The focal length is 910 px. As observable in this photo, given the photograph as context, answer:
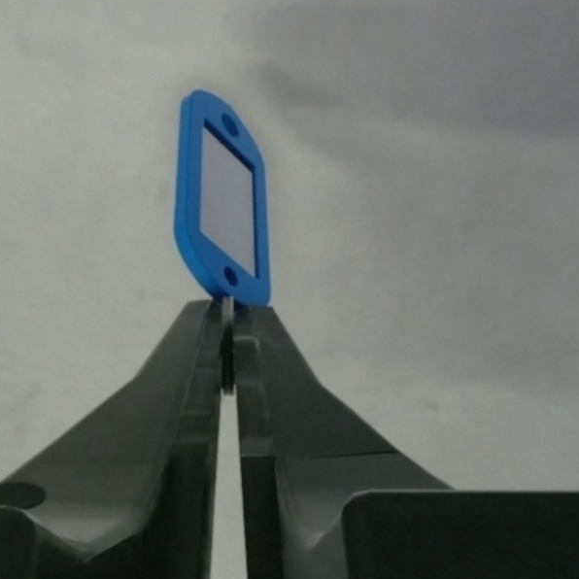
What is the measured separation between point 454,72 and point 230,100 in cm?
4.7

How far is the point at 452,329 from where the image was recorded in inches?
8.62

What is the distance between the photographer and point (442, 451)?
0.241 meters

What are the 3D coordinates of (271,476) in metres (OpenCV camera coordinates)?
(-0.002, 0.018, 0.089)

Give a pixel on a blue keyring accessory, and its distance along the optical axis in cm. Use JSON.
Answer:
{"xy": [217, 217], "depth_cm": 15.3}

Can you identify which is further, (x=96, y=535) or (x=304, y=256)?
(x=304, y=256)

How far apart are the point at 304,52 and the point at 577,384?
10.7 cm

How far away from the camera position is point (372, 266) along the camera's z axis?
0.211 metres

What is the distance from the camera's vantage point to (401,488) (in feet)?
0.263

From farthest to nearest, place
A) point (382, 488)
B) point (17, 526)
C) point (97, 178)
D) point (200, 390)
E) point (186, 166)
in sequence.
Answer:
point (97, 178) > point (186, 166) > point (200, 390) > point (382, 488) > point (17, 526)

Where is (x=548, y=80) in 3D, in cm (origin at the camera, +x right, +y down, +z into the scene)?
(5.2, -4.2, 18.3)

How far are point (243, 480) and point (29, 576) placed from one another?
2.13 inches

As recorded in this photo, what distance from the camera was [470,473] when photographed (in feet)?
0.802

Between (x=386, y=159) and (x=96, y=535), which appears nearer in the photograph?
(x=96, y=535)

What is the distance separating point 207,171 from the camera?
0.157 metres

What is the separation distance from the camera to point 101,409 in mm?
99

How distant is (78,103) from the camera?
0.193 meters
